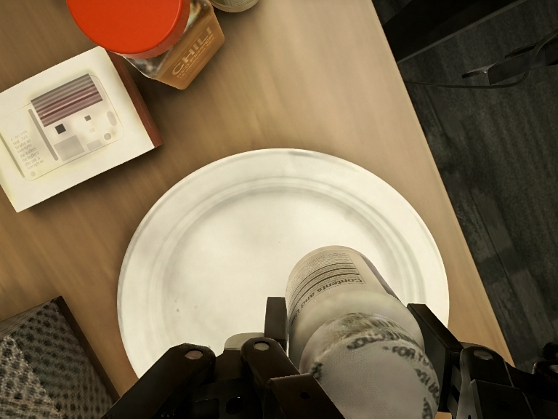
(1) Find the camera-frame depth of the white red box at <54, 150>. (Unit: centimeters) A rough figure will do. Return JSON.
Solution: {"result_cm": 24}
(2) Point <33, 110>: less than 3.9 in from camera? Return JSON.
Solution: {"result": false}
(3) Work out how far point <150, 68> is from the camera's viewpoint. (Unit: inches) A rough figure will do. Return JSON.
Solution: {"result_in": 7}
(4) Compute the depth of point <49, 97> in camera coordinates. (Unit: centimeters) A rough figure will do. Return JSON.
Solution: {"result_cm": 23}
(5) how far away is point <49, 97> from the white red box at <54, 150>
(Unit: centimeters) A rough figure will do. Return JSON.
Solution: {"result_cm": 3}
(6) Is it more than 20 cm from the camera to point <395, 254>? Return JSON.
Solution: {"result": true}
